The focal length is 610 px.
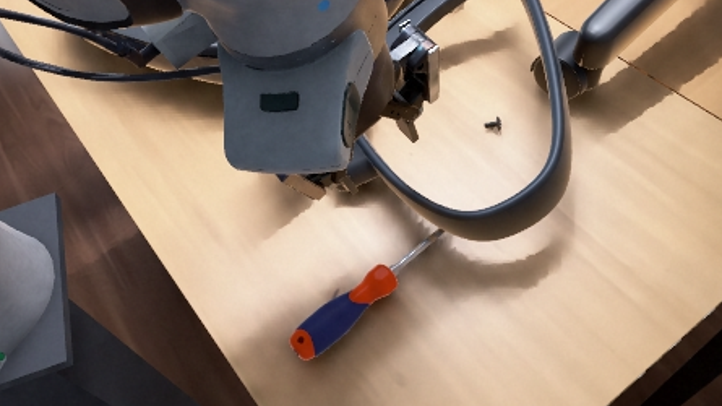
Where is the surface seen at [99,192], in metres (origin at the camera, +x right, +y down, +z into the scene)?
(-0.702, -0.028, 1.599)

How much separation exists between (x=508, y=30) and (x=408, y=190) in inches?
11.05

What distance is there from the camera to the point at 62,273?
0.575 m

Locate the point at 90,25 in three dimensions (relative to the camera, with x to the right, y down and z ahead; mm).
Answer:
(-132, -86, 291)

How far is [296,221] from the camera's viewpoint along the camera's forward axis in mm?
596

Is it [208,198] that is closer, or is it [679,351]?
[208,198]

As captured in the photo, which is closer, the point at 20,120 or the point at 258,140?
the point at 258,140

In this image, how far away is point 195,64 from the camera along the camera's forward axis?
2.122 ft

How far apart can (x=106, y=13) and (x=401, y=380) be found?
1.170 ft

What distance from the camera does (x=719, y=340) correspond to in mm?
843

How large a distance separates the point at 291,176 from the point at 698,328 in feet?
3.730

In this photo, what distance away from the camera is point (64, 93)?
2.395ft

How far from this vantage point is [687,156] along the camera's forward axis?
591 millimetres

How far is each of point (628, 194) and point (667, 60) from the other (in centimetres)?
17.5

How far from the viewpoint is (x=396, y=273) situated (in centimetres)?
53.9

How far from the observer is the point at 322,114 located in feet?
0.981

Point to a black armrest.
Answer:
[500,221]

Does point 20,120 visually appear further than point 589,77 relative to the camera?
Yes
